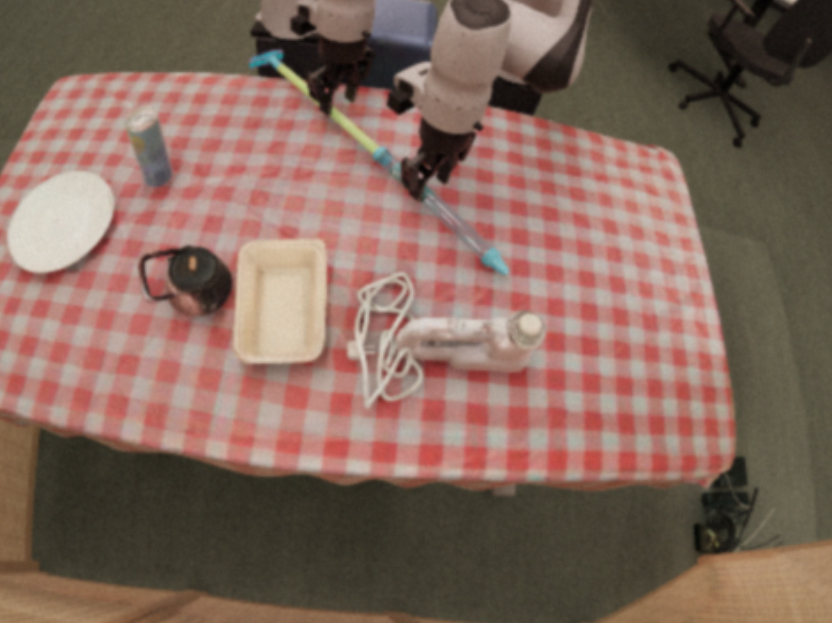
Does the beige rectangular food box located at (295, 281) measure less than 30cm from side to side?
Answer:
yep
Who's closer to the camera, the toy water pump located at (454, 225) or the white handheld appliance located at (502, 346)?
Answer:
That's the white handheld appliance.
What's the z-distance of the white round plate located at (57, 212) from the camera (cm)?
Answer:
Approximately 76.3cm.
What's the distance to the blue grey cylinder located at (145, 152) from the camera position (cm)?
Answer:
I'd say 72.5cm.
